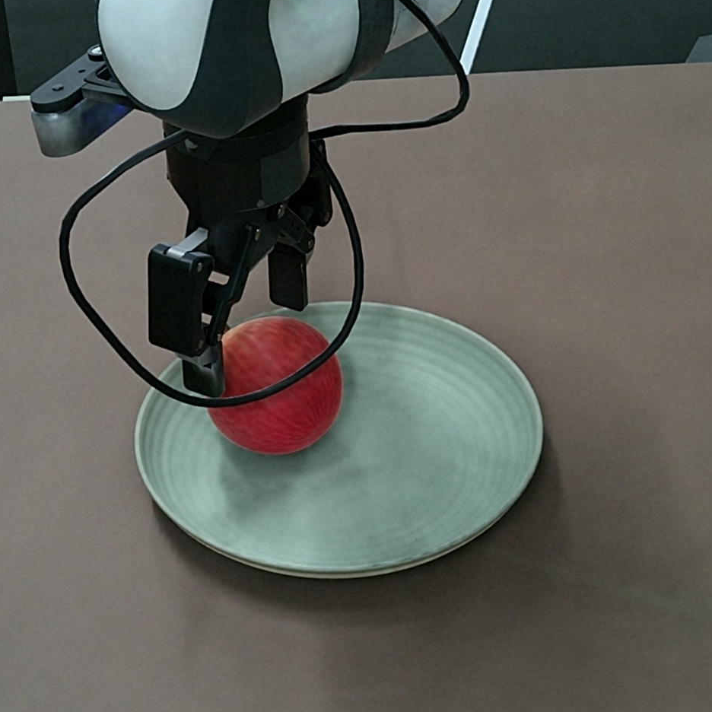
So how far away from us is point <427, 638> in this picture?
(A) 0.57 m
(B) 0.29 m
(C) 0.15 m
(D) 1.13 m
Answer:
D
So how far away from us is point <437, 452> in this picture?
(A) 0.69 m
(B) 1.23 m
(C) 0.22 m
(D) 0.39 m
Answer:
B
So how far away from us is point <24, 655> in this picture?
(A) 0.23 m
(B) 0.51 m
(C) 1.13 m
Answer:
C
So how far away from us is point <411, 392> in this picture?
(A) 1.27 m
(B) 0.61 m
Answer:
A
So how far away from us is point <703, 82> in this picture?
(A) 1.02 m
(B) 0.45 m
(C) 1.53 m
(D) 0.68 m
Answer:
C
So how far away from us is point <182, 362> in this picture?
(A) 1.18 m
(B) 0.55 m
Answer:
A
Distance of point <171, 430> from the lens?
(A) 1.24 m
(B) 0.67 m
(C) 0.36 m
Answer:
A
